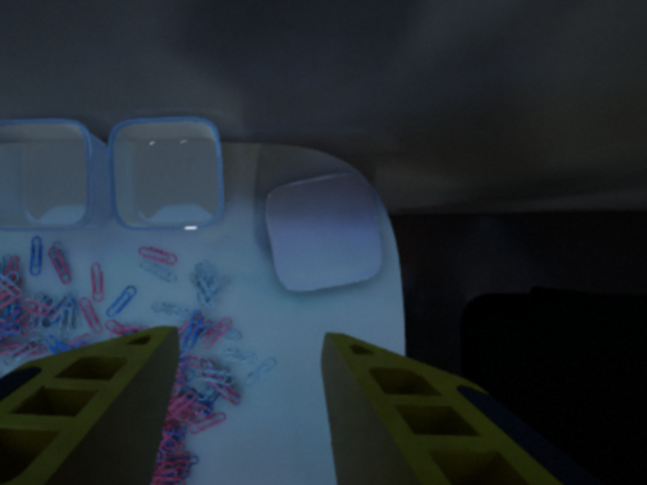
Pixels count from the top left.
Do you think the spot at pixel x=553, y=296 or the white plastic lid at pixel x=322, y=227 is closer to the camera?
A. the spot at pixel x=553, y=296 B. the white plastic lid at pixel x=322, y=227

B

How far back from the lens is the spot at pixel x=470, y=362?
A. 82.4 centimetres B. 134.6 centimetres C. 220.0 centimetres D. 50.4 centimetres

D

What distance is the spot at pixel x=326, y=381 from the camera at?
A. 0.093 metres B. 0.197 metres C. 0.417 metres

A

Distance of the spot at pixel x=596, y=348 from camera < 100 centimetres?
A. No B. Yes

B

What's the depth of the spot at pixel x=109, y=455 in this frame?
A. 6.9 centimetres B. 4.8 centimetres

B

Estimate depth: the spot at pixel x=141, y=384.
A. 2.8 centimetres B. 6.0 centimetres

B

